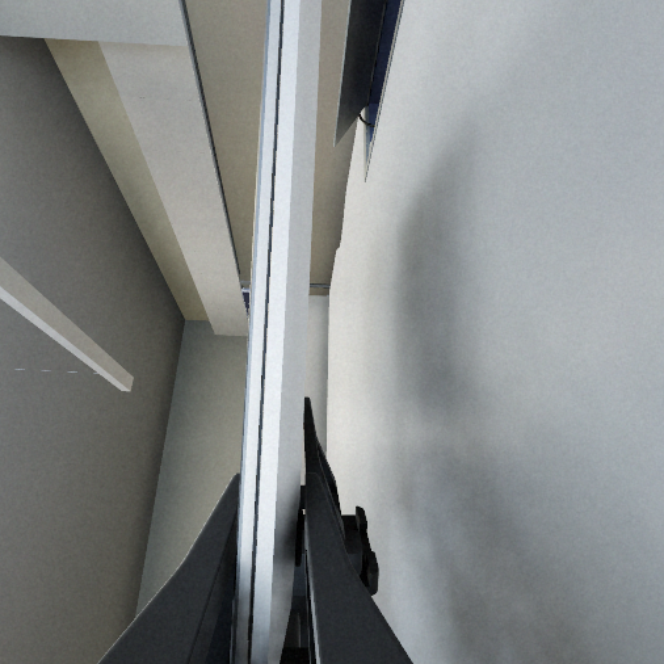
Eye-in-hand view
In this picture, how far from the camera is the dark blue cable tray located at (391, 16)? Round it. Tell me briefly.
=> About 53 cm from the camera.
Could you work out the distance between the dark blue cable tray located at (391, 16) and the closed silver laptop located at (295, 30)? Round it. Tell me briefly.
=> 54 cm
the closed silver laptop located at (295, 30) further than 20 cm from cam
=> no
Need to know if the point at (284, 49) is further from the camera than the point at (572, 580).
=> no
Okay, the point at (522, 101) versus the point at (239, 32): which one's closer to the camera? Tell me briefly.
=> The point at (522, 101) sits closer.
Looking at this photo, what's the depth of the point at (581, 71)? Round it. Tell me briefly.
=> 13 cm from the camera.
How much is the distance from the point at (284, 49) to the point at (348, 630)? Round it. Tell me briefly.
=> About 11 cm.
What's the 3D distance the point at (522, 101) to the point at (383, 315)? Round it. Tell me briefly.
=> Around 27 cm, point to point.
